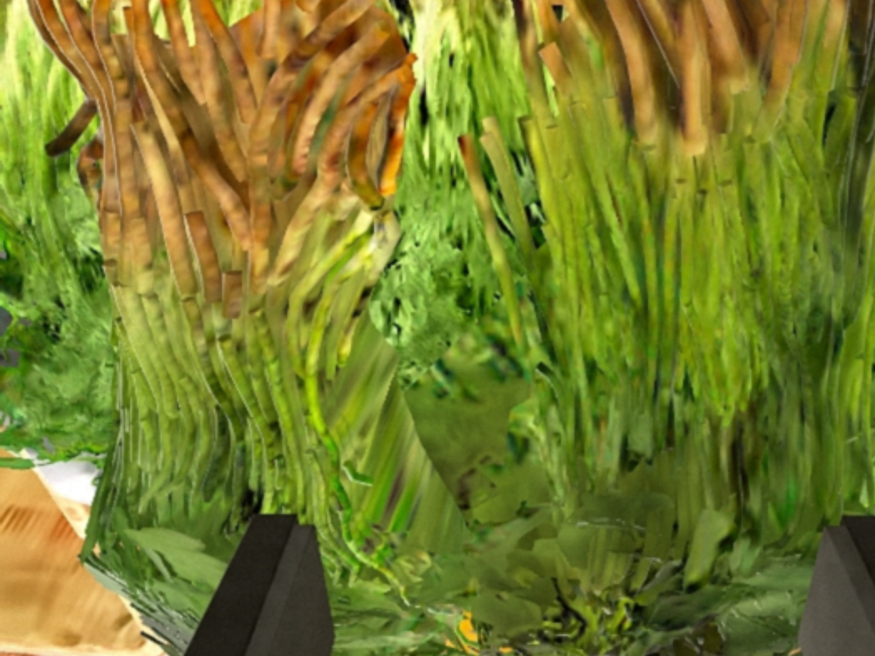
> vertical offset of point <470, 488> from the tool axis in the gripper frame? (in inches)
down 5.1 in
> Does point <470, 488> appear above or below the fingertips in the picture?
above
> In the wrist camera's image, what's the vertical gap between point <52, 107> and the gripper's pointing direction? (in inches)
up 0.8 in
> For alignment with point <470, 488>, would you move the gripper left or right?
left
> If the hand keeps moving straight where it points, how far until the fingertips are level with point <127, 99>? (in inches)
roughly 3.5 in
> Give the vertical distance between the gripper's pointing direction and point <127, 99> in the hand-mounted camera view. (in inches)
up 2.2 in
